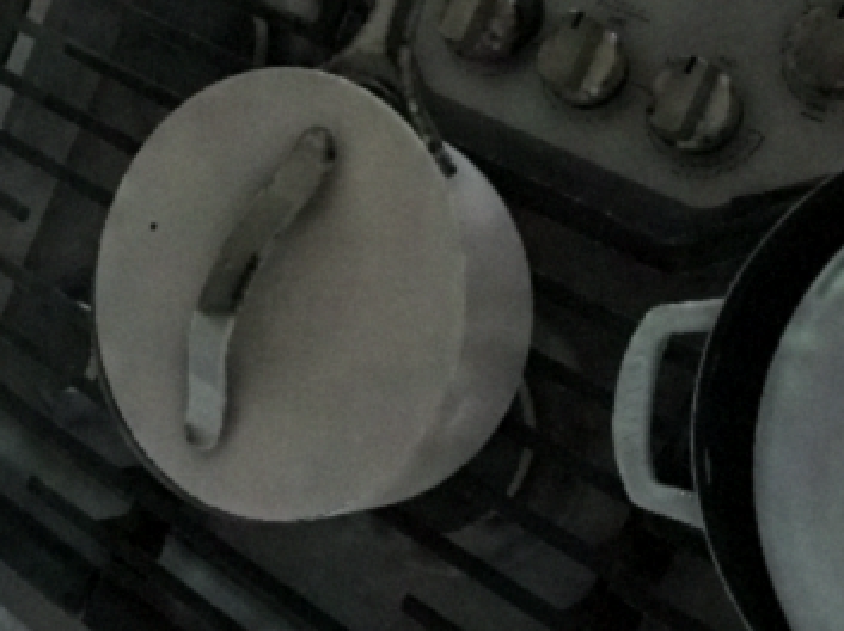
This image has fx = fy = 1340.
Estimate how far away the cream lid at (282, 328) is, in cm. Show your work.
Physical span: about 20.0 cm
Endpoints: (282, 66), (282, 520)
Span in the image = 520 - 66 = 454 px
Distance from the camera = focal length * physical span / span in the image = 1340 * 20.0 / 454 = 59.0 cm
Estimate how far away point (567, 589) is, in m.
0.70
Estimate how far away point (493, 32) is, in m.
0.69
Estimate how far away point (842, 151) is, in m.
0.62
